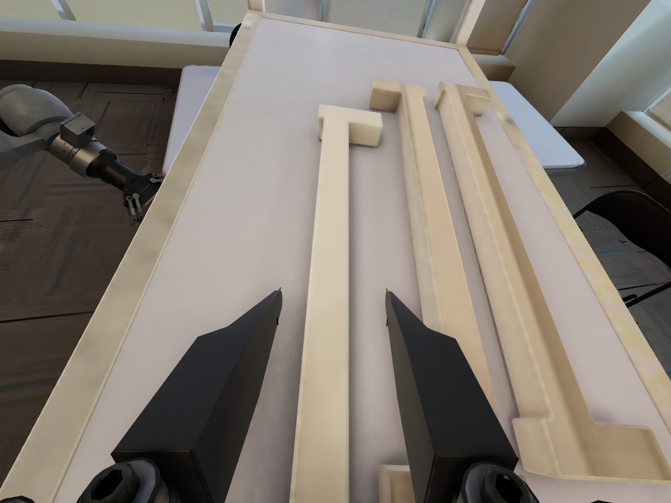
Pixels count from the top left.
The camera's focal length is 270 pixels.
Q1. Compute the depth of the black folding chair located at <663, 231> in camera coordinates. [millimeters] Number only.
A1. 1039

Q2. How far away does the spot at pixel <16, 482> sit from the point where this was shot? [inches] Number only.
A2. 3.2

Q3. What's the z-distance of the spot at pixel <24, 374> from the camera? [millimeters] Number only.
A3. 1215

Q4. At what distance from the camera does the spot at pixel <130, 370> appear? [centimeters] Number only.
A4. 10.0

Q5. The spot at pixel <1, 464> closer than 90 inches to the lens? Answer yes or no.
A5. Yes

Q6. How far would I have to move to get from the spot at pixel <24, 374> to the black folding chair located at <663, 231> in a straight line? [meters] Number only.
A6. 2.777

